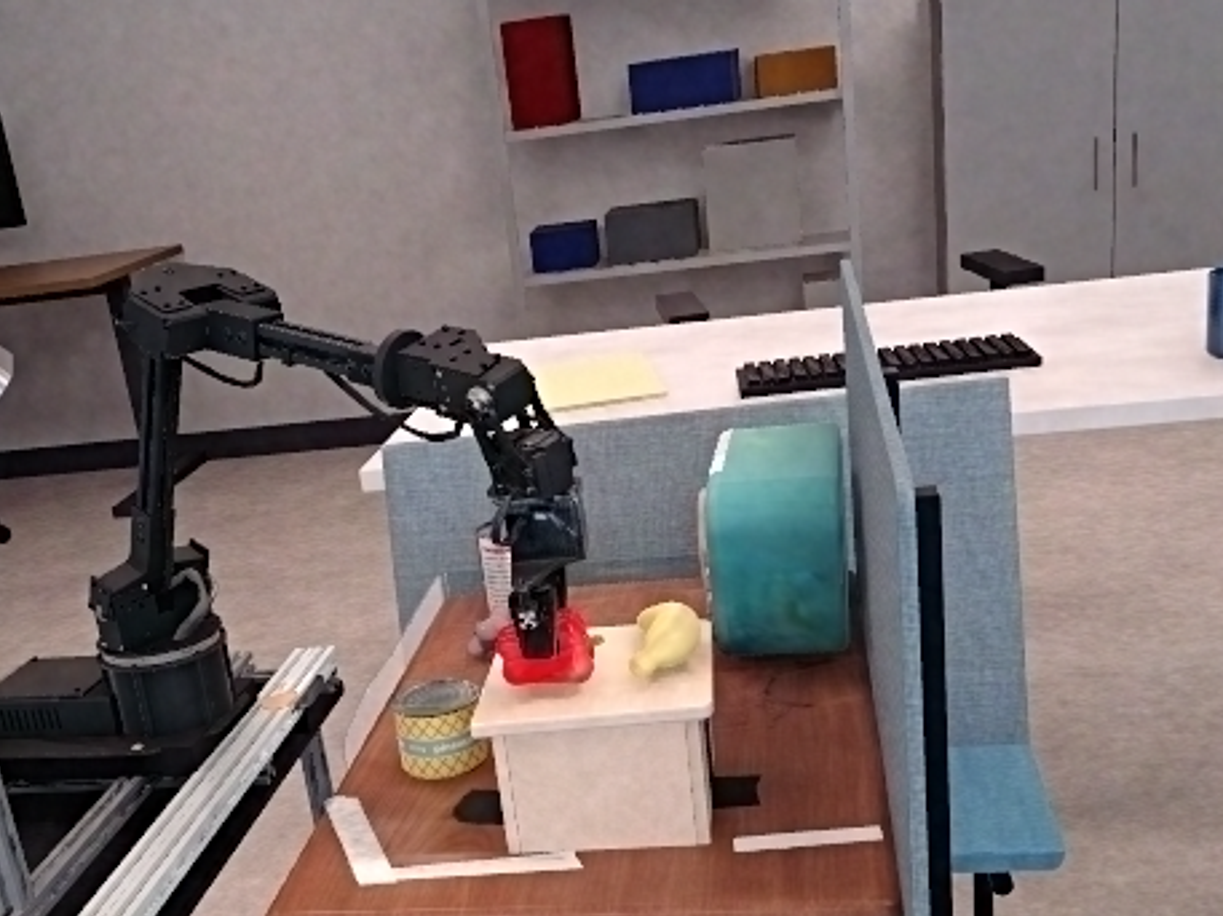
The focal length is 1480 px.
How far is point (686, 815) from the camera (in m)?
0.946
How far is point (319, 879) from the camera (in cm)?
97.7
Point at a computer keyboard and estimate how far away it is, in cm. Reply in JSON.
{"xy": [972, 357], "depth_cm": 179.0}
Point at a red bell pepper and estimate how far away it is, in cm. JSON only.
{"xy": [547, 670], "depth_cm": 93.9}
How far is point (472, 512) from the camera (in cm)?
149.0
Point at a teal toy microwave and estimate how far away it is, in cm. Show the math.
Position in the image: (766, 585)
Opposite edges: (698, 543), (845, 536)
Apparent span = sqrt((845 - 698)^2 + (543 - 536)^2) = 147 px
True span: about 12.4 cm
Distance from the camera = focal length * true span / apparent span = 1480 * 12.4 / 147 = 124.8 cm
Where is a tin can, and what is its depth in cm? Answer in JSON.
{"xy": [429, 711], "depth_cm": 108.3}
